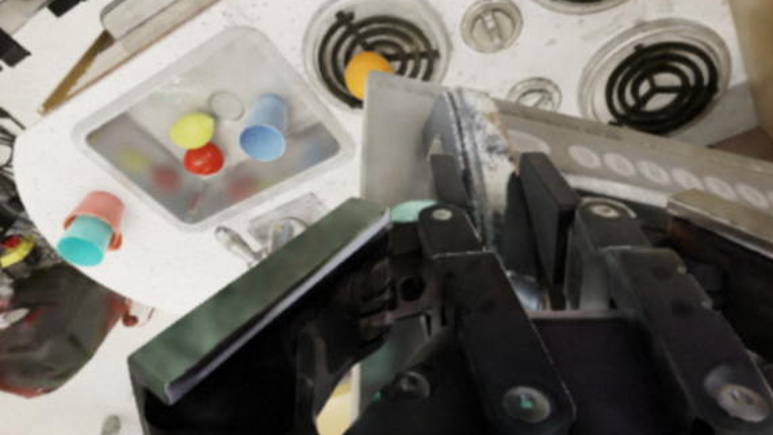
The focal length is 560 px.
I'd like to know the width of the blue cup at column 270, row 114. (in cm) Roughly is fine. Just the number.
4
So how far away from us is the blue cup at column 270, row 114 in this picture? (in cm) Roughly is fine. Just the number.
59
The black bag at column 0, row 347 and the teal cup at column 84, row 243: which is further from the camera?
black bag
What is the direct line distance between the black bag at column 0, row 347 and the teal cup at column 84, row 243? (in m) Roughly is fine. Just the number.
1.02
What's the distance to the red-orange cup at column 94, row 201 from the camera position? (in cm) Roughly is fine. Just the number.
61
